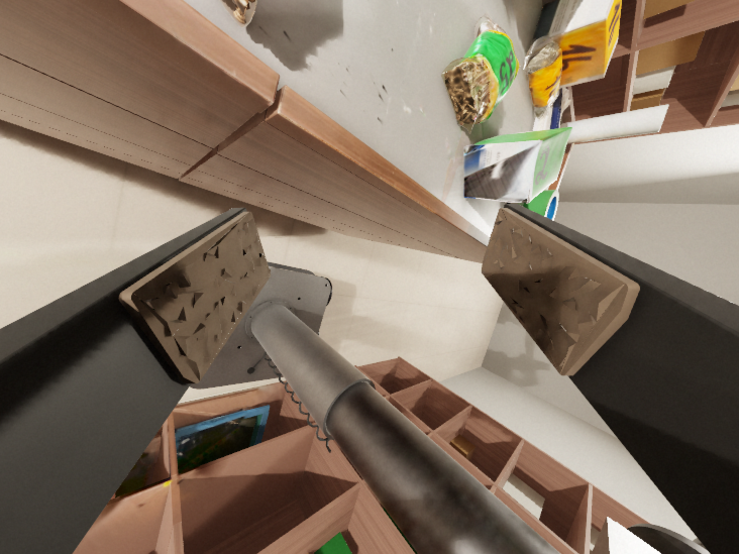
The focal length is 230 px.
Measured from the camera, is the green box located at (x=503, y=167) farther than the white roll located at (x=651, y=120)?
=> no
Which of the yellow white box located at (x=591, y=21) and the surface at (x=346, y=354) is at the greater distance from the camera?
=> the surface at (x=346, y=354)
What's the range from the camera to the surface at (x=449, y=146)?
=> 0.313 m
